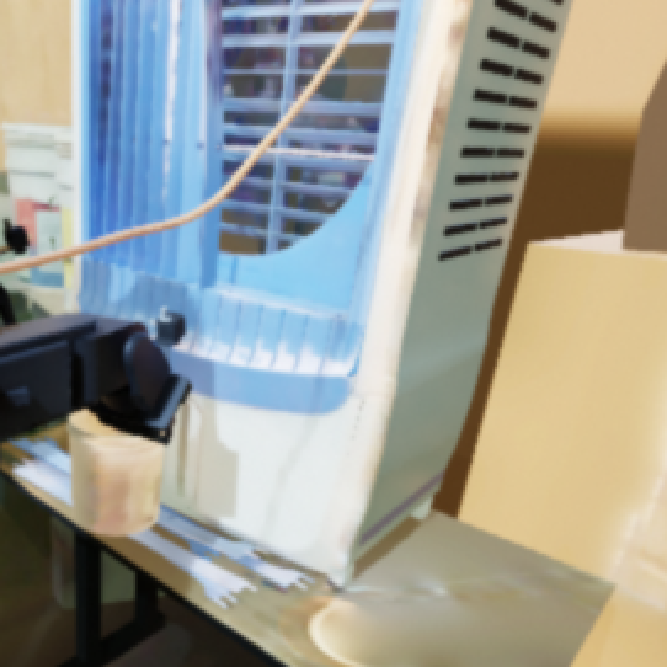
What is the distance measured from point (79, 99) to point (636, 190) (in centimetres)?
73.6

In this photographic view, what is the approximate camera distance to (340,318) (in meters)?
0.770

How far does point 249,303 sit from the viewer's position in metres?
0.812

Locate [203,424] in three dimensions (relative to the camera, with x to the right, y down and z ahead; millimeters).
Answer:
(-177, 124, 875)

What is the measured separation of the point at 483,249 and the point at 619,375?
0.284 meters

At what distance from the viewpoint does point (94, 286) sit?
94.5 cm

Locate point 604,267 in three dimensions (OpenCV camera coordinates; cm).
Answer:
(33.6, -7.3, 102.6)

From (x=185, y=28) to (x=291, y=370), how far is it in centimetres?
39.9

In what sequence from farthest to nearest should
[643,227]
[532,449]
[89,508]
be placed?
[532,449] → [643,227] → [89,508]

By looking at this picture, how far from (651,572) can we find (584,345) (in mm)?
339

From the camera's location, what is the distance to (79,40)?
891mm

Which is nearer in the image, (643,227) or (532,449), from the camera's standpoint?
(643,227)

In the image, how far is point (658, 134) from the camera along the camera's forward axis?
1012mm

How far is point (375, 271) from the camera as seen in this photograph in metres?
0.745

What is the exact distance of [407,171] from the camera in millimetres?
717

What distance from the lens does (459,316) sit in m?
0.913

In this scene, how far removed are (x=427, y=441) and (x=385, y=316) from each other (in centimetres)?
25.8

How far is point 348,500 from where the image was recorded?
809 millimetres

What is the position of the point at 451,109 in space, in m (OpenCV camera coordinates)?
(0.097, -0.202, 0.720)

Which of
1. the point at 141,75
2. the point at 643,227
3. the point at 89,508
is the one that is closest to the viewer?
the point at 89,508

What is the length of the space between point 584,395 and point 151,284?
0.633 metres

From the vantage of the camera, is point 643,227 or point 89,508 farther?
point 643,227
